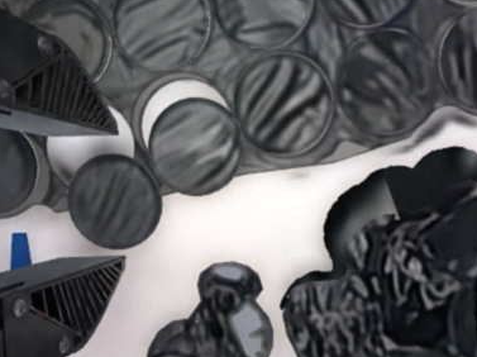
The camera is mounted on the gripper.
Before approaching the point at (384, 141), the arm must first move 11cm to the right and 3cm up.
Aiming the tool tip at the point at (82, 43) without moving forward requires 1cm to the left and 7cm up.
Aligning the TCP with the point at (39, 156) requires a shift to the left.
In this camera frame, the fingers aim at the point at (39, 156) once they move up.
